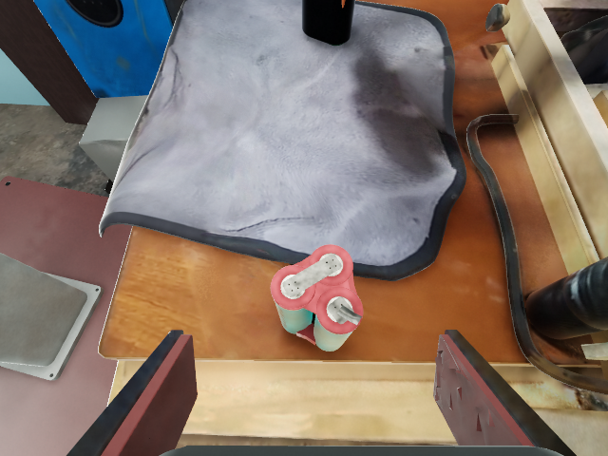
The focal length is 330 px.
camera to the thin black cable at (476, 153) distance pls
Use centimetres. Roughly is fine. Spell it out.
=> twenty-four centimetres
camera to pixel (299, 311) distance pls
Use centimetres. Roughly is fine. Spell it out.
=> fourteen centimetres
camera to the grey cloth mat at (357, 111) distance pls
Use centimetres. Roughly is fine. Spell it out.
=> twenty-six centimetres
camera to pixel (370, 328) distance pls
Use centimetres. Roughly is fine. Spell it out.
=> nineteen centimetres
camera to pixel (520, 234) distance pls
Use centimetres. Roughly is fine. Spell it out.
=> twenty-two centimetres
